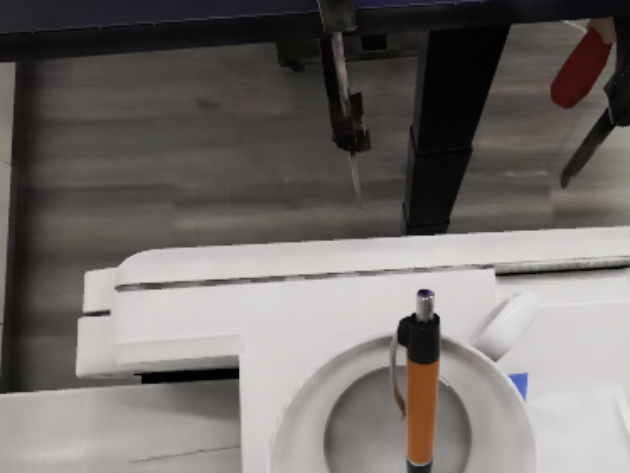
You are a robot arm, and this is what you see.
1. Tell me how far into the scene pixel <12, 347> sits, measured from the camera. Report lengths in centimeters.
135.8
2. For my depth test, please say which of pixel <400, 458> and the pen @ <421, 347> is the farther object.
pixel <400, 458>
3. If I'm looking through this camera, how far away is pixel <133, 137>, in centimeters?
155.3
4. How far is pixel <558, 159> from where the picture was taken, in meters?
1.282
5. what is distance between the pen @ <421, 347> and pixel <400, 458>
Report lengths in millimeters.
110
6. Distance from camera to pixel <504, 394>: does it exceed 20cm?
No
